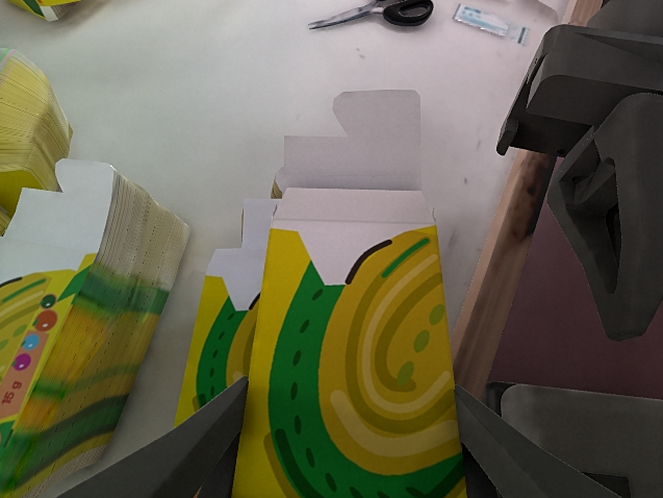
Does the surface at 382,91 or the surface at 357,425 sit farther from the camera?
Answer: The more distant is the surface at 382,91.
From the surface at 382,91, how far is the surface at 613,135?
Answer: It's about 8.3 centimetres.
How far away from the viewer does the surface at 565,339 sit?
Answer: 95.1 centimetres, roughly.
